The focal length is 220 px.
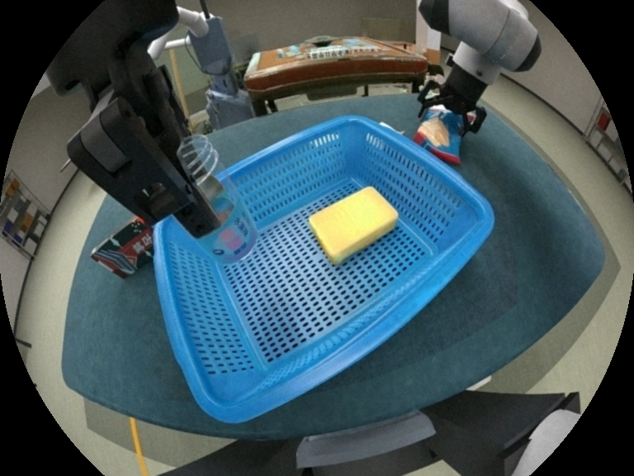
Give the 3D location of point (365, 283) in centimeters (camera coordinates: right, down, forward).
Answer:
(6.0, 5.7, 26.4)

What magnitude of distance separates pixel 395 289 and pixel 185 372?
23.8 cm

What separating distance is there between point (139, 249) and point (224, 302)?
0.207 meters

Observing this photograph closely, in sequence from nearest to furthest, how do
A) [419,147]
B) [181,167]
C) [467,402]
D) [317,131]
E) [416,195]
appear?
1. [181,167]
2. [419,147]
3. [416,195]
4. [317,131]
5. [467,402]

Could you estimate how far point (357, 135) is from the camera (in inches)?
12.26

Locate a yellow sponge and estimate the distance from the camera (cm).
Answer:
[375, 217], 28.1 cm

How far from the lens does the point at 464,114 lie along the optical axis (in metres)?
0.321

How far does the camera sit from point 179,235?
0.258m

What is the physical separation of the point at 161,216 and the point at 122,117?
0.051 m

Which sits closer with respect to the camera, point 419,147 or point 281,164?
point 419,147

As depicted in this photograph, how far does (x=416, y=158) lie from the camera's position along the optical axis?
0.241m

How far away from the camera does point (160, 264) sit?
0.201 meters

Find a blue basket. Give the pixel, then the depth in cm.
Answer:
(219, 398), 13.2 cm

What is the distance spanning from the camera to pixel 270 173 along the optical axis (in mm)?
289

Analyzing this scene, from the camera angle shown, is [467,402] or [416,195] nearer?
[416,195]

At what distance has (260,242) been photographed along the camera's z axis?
12.50 inches

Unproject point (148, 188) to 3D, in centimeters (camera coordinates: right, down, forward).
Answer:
(-8.6, -2.5, 8.7)

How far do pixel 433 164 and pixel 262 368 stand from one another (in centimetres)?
31.4

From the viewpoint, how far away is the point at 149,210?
78 mm
